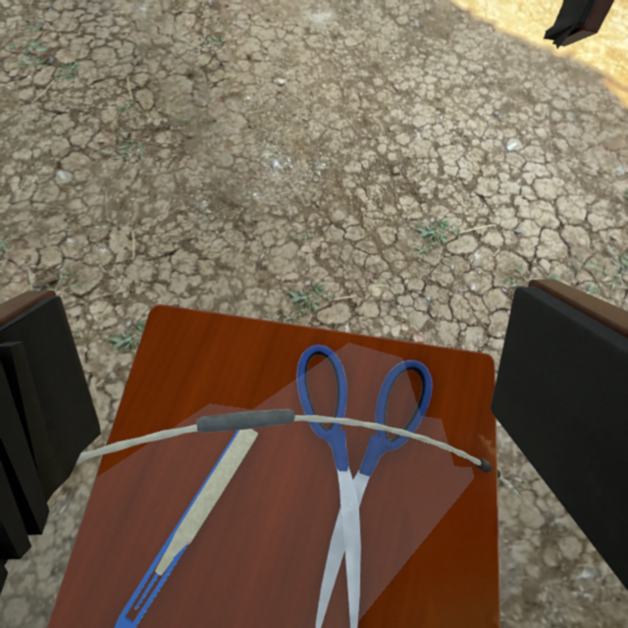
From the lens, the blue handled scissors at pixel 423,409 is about 0.260 metres away.
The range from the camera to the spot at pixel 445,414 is 0.268 metres.
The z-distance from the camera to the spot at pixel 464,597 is 0.230 metres.
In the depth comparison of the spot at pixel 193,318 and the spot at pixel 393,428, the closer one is the spot at pixel 393,428.
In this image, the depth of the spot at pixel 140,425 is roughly 0.259 metres.
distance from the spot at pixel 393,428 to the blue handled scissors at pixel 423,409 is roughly 0.069 metres
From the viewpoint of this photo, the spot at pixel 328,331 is 0.287 metres away.
